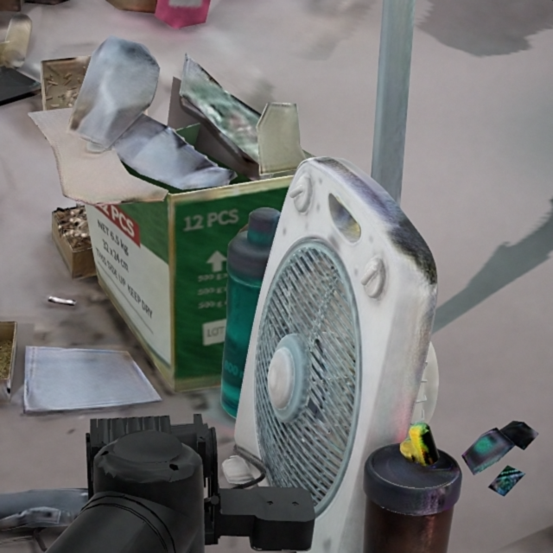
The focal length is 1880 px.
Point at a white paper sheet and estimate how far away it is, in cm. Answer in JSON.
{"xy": [44, 375], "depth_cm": 214.6}
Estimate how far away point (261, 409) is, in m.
1.938
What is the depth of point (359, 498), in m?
1.724
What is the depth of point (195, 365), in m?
2.134
